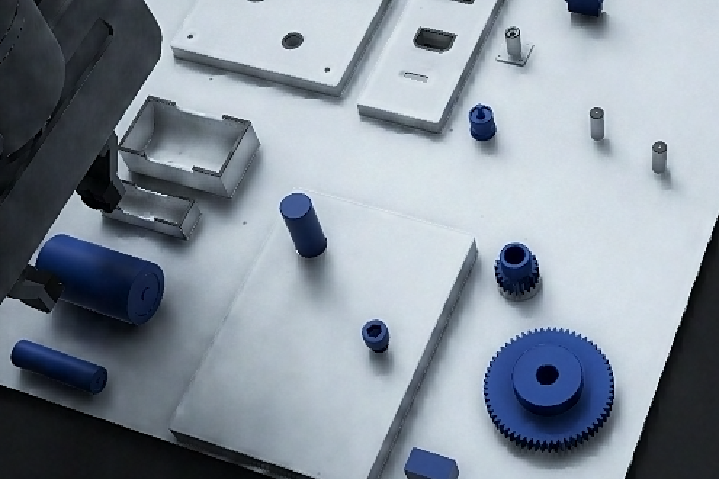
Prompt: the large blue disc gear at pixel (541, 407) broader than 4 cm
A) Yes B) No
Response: A

